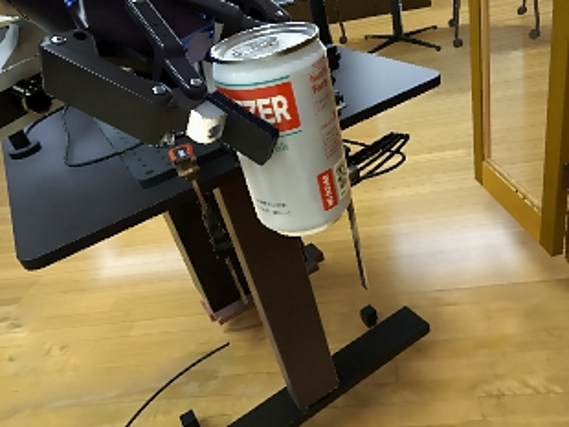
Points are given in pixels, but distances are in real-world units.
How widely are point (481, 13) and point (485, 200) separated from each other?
667 mm

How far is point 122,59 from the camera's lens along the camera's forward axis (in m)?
0.252

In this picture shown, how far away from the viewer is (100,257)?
193.2 cm

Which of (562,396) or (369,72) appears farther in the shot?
(562,396)

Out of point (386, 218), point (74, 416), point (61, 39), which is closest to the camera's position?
point (61, 39)

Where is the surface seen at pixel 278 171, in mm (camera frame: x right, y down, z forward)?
(-3, -21, 252)

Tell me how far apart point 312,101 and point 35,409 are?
1437mm

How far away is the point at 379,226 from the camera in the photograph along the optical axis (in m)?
1.669

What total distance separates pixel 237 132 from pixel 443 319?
1.162 meters

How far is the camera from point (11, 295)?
1857 mm

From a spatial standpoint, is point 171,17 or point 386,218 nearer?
point 171,17

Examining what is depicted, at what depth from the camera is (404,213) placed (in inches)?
66.69

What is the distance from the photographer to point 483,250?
4.739 feet

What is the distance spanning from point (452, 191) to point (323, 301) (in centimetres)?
66.3

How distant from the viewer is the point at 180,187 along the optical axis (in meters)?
0.599

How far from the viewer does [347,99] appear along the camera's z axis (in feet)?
2.319

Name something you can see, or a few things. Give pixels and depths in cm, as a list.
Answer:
- cabinet door (514, 68): 112.0 cm
- seltzer can (261, 70): 22.4 cm

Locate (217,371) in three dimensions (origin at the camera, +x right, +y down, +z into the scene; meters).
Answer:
(-0.172, 0.415, 1.320)
